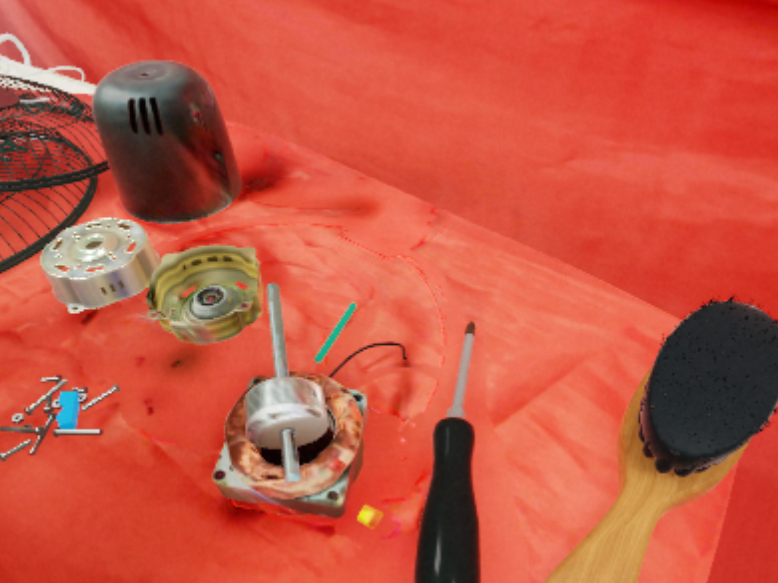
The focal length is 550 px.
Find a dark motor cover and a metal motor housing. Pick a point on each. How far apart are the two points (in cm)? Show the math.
Dark motor cover: pixel (160, 154), depth ≈ 44.2 cm
Metal motor housing: pixel (130, 272), depth ≈ 41.3 cm
Offset in the image plane ≈ 9.8 cm
Depth offset = 44.2 - 41.3 = 2.9 cm
Straight-line distance = sqrt(offset in the image plane^2 + depth offset^2) = sqrt(9.8^2 + 2.9^2) = 10.2 cm
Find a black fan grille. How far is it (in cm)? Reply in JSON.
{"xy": [30, 250], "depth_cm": 45.2}
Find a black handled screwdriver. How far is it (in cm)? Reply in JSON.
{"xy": [443, 572], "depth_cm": 25.1}
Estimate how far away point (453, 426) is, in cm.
30.7
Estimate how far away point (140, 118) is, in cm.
42.3
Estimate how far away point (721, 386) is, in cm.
30.0
